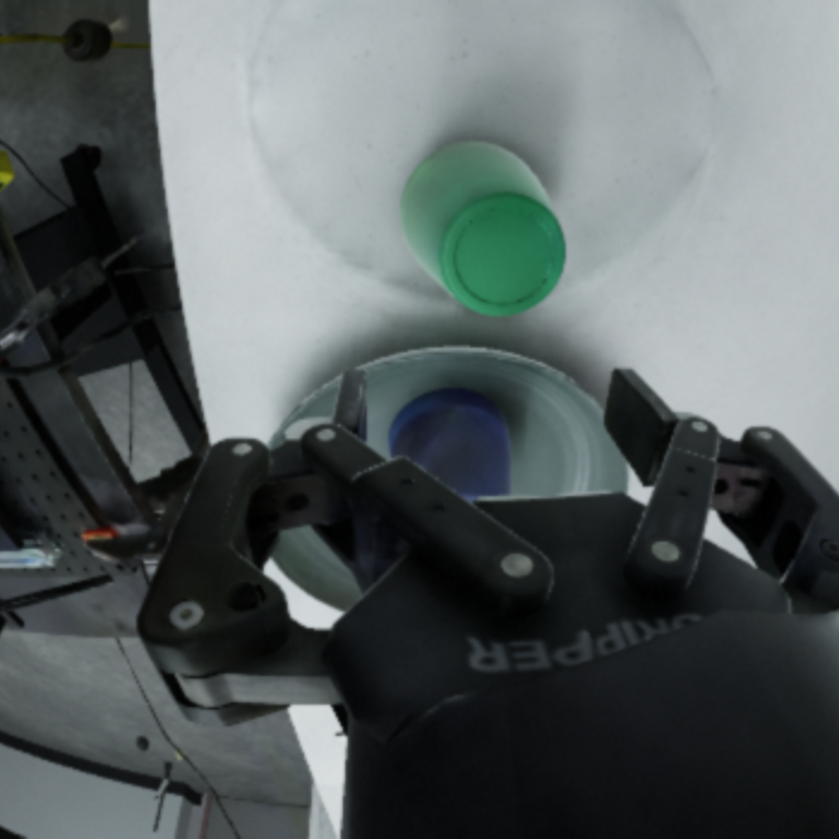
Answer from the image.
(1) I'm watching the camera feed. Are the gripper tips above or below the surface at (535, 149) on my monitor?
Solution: Below
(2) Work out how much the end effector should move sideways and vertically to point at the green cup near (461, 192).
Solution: Left by 0.4 centimeters; up by 5.7 centimeters
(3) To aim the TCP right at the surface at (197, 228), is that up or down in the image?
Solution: Up
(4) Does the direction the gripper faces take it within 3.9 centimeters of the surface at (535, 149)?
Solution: Nope
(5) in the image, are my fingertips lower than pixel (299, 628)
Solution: Nope
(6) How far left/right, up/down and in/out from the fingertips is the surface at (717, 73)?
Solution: Right by 15.1 centimeters; up by 13.7 centimeters; forward by 11.3 centimeters
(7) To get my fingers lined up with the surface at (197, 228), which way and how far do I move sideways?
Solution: Left by 13.7 centimeters
